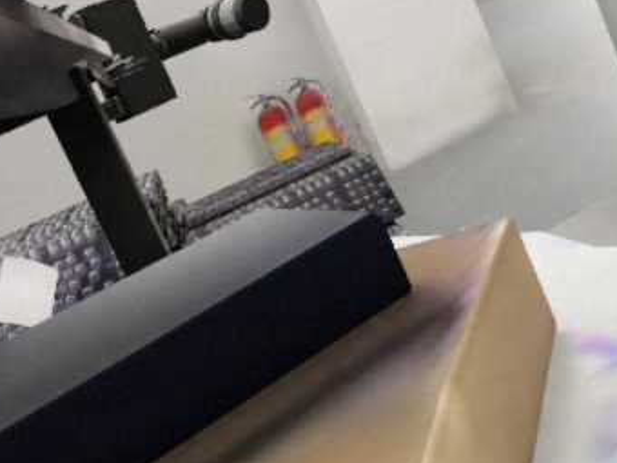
distance from the surface at x=167, y=44 to the surface at x=352, y=325?
A) 2493 millimeters
B) 3900 millimeters
C) 1594 millimeters
D) 1019 millimeters
D
Looking at this photo, what's the depth of the surface at x=298, y=269?
A) 77 millimeters
B) 158 millimeters
B
Is the surface at x=352, y=325 more remote from the camera than the surface at x=385, y=373?
A) Yes
B) No
A
Checking: how far is the surface at x=88, y=434 from my camera right now?
A) 78 millimeters
B) 141 millimeters
B
Tell me the distance between the surface at x=298, y=269 and the surface at x=84, y=384.
A) 83 millimeters
B) 44 millimeters
B
